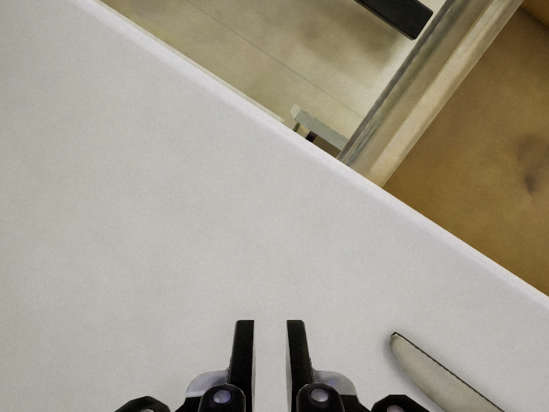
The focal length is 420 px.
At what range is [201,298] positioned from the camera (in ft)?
0.647

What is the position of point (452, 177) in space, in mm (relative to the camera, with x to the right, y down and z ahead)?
(147, -23, 347)

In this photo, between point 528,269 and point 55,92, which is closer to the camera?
point 55,92

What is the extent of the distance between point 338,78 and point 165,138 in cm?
87.6

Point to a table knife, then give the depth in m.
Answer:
(427, 378), 0.202 m

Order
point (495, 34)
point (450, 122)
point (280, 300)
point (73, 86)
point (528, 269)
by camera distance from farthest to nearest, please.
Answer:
point (528, 269), point (450, 122), point (495, 34), point (280, 300), point (73, 86)

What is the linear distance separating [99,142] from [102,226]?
0.125ft

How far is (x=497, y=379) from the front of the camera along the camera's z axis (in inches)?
8.07

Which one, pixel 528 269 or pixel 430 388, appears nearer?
pixel 430 388

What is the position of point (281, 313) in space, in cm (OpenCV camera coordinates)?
(0.3, 5.1, 19.8)

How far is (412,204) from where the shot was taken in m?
0.355

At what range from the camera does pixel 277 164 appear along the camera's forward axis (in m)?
0.180

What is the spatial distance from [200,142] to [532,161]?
0.289 metres

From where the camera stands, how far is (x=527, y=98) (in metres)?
0.325

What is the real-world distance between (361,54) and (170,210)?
897mm

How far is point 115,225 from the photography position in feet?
0.619

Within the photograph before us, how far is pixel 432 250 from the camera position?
0.189 m

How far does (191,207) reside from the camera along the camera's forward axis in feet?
0.610
